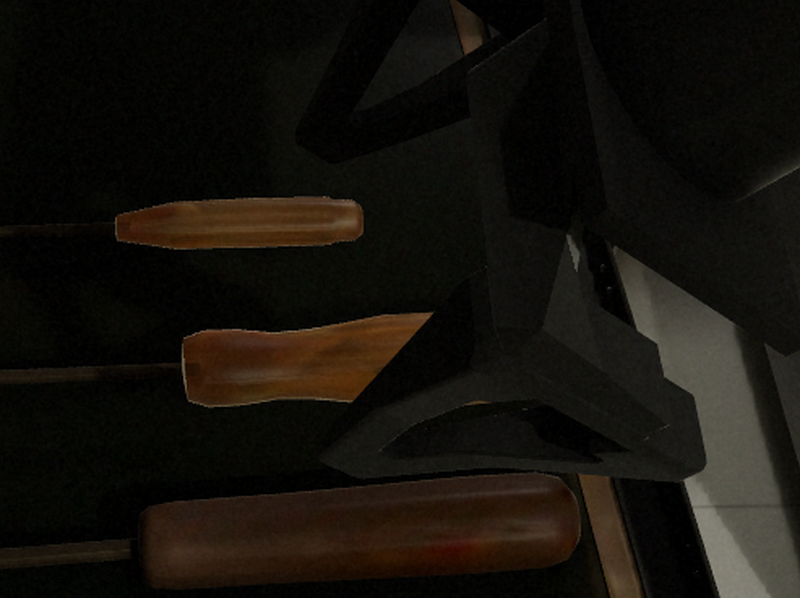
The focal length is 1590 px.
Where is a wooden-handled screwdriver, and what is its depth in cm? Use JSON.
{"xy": [325, 217], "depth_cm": 49.9}
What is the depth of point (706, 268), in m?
0.29
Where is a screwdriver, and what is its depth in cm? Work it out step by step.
Position in the image: (453, 529)
Opposite edges: (150, 505), (157, 588)
Span in pixels = sqrt((157 - 150)^2 + (588 - 505)^2) = 83 px
Real span: about 2.2 cm
Distance = focal length * real span / span in pixels = 1590 * 2.2 / 83 = 42.1 cm
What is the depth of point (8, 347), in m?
0.47
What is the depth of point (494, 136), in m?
0.31
